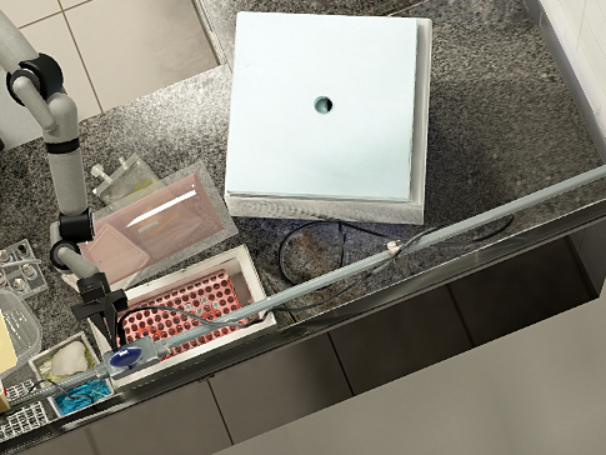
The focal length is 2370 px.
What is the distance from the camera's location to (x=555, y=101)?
4.788 metres

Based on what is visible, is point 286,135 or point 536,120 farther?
point 536,120

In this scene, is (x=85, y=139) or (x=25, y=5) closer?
(x=85, y=139)

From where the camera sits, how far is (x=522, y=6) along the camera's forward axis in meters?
4.840

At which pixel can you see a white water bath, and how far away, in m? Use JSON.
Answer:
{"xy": [239, 261], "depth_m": 4.602}

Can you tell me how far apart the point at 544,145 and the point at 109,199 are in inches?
34.68

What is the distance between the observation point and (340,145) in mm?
4458

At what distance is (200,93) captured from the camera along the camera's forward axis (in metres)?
4.835

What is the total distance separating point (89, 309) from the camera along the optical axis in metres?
4.337

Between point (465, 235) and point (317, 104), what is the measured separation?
0.452 metres

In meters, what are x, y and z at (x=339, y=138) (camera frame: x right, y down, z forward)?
(0.068, -0.168, 4.462)

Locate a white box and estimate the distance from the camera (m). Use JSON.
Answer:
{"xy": [49, 353], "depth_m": 4.662}

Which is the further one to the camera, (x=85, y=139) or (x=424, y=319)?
(x=424, y=319)

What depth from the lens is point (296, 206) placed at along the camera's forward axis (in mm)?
4520

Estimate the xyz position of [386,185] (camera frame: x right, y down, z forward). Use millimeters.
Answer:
(156, -78, 4435)

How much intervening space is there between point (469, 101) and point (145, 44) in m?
1.228

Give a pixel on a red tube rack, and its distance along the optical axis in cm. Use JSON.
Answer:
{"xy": [220, 289], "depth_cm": 459.4}

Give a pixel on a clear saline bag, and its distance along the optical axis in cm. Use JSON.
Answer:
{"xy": [126, 180], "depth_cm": 478.7}

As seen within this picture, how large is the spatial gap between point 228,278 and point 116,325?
308 mm

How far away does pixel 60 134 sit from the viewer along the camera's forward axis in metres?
4.312

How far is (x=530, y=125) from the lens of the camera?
4.779m
